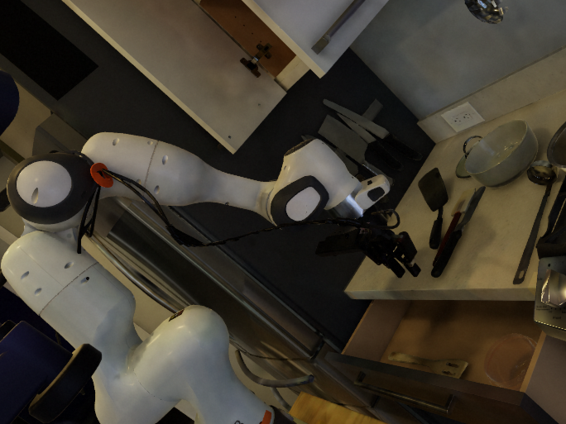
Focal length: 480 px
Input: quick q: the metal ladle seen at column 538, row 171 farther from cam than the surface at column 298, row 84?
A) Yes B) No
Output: B
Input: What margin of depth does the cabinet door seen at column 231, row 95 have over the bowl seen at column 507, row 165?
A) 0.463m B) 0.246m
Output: B
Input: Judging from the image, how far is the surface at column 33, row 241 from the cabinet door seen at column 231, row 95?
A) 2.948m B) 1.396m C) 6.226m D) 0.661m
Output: D
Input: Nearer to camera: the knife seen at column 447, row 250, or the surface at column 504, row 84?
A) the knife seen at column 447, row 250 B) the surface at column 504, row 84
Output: A
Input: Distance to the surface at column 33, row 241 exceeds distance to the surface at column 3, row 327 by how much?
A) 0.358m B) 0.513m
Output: B
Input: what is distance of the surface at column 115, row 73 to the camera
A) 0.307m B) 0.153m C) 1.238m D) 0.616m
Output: C
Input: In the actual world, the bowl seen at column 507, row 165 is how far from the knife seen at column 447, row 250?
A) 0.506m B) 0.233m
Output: B
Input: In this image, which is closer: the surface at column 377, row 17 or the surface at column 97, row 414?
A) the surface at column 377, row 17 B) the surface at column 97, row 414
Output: B
